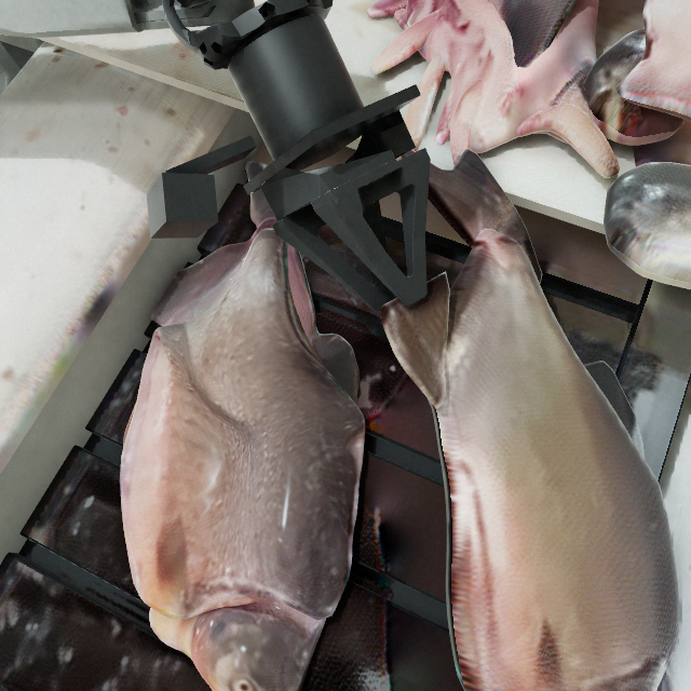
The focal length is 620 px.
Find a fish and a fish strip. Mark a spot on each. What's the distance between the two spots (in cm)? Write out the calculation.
Fish: pixel (227, 431), depth ≈ 46.6 cm
Fish strip: pixel (393, 56), depth ≈ 45.3 cm
Gap across the image ≈ 30.0 cm
Depth gap = 46.6 − 45.3 = 1.3 cm
Distance = √(gap across the image² + depth gap²) = √(30.0² + 1.3²) = 30.0 cm
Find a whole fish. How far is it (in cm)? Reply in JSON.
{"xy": [543, 607], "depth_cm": 35.4}
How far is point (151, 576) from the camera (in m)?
0.440
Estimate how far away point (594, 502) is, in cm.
37.7
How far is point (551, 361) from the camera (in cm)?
38.2
